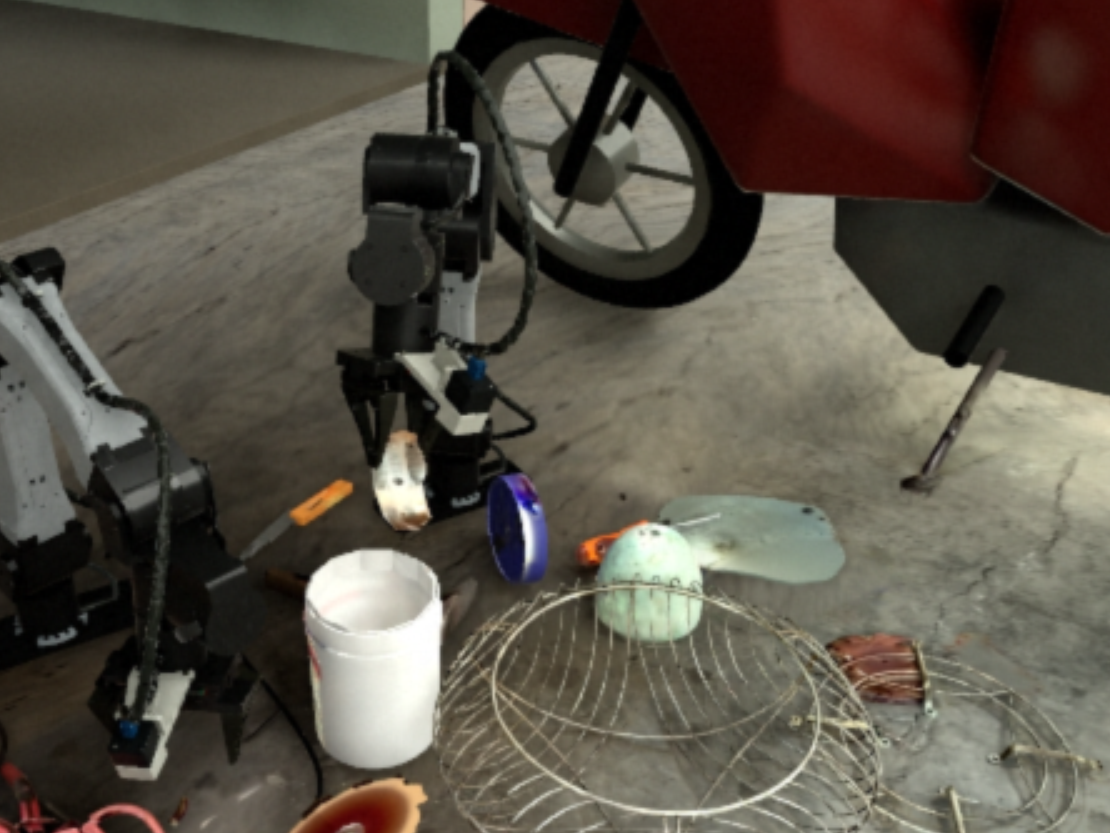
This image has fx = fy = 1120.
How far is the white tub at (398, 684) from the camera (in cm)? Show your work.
Real size: about 20.1 cm
Edges: (373, 550), (373, 767)
Size in pixels = 767 - 550 = 217 px
Distance from the camera = focal length * real size / size in pixels = 1120 * 20.1 / 217 = 103.7 cm
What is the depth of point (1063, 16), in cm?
106.7
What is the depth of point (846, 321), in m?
1.864
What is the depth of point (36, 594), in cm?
115.2
